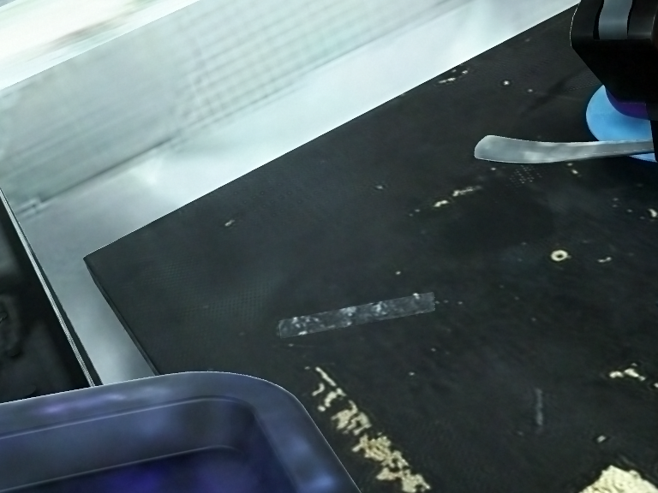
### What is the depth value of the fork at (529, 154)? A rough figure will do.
18 inches

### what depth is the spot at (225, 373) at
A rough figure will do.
12 inches

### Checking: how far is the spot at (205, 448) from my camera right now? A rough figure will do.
12 inches

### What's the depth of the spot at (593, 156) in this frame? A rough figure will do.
17 inches

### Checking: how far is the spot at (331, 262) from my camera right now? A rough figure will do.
19 inches

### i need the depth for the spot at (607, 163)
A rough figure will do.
20 inches

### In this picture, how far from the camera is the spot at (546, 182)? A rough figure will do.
20 inches

